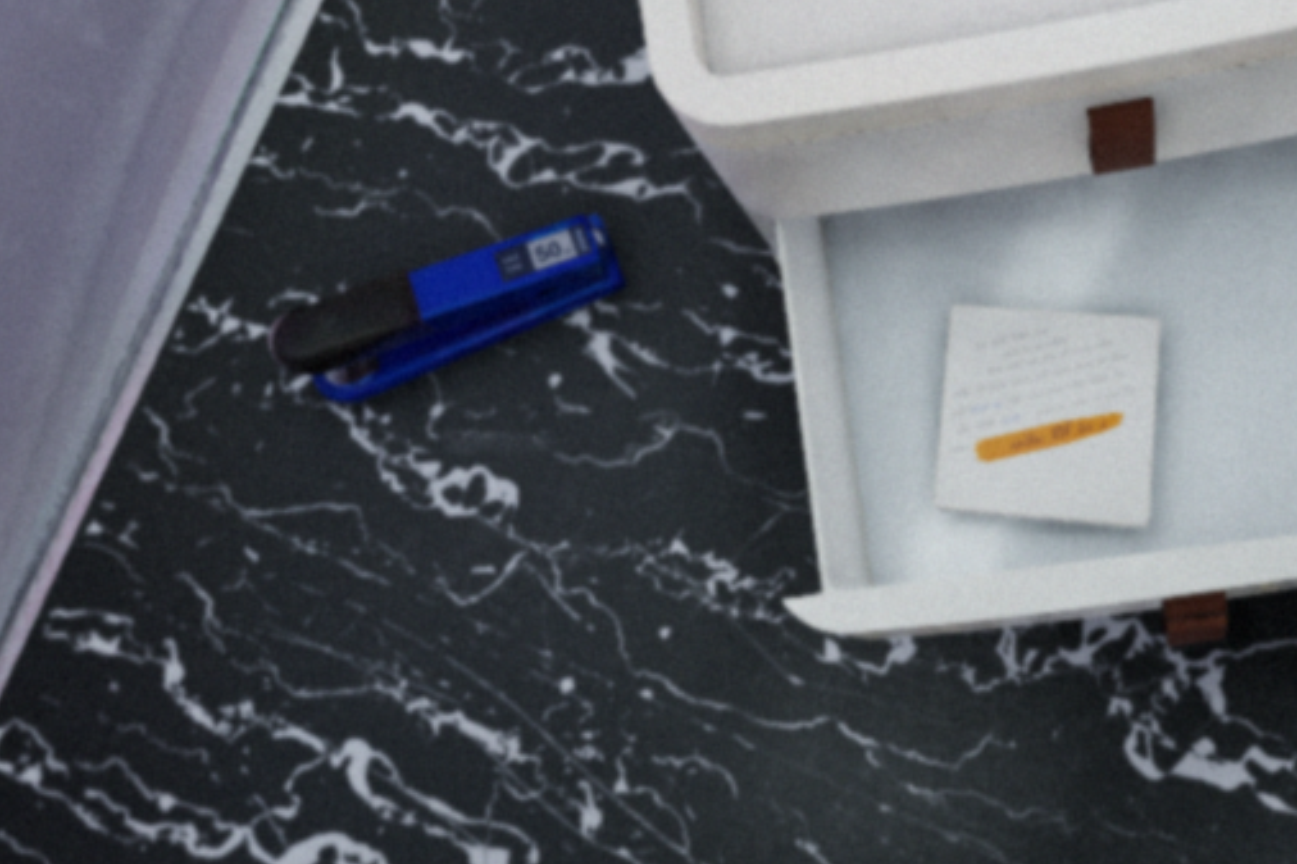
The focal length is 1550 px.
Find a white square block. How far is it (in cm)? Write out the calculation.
Pixel: (1047, 385)
Edge pixels: (940, 405), (1155, 424)
Size in pixels = √((1155 - 940)² + (424 - 405)²) = 216 px
Actual size ≈ 7.9 cm
Distance = focal length · actual size / size in pixels = 1550 · 7.9 / 216 = 56.7 cm
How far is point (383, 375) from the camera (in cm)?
71.8
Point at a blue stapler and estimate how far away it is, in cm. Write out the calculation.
Pixel: (457, 321)
Edge pixels: (291, 369), (612, 248)
Size in pixels = √((612 - 291)² + (369 - 248)²) = 343 px
Actual size ≈ 14.9 cm
Distance = focal length · actual size / size in pixels = 1550 · 14.9 / 343 = 67.3 cm
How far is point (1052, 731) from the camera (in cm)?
63.9
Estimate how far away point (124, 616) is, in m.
0.72
